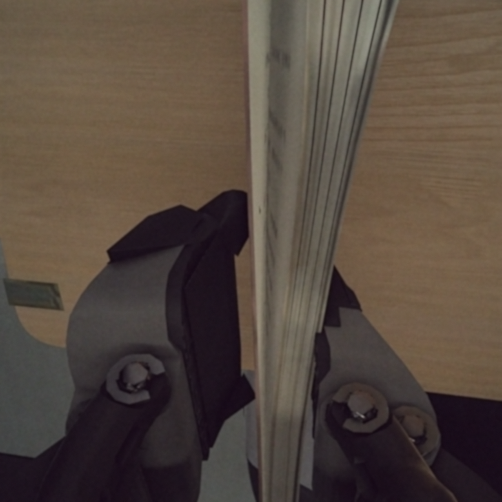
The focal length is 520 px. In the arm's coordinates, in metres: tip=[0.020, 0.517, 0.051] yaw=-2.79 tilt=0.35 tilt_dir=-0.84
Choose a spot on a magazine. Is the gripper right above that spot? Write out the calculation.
Magazine: at (319, 76)
Spot straight below the gripper: (285, 217)
Error right in the image ~ 0.011 m
Error up in the image ~ 0.045 m
Image right, in the arm's axes = (cos(yaw), sin(yaw)) = (cos(-2.79), sin(-2.79)) = (-0.939, -0.344)
Image up, in the arm's axes = (-sin(yaw), cos(yaw)) = (0.344, -0.939)
Move = error right * image right + error up * image up = 0.011 * (-0.939, -0.344) + 0.045 * (0.344, -0.939) = (0.005, -0.046) m
Target = tip + move = (0.020, 0.517) + (0.005, -0.046) = (0.025, 0.471) m
Length of the move = sqrt(0.005**2 + (-0.046)**2) = 0.046 m
Lined up (within 0.02 m)? 0.046 >= 0.02, so no
